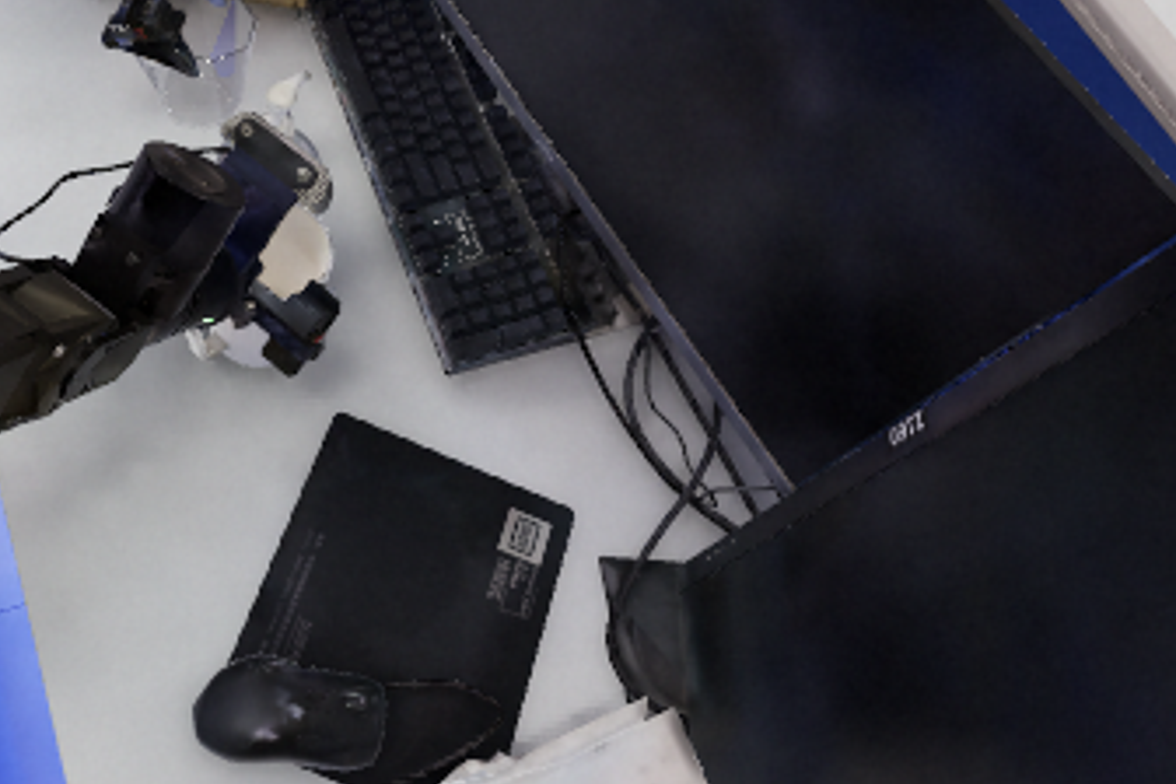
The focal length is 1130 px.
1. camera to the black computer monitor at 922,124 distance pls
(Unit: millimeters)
It's 575 mm away.
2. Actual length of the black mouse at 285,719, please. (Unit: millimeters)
Somewhere around 125 mm.
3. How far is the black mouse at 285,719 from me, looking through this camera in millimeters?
Roughly 715 mm.
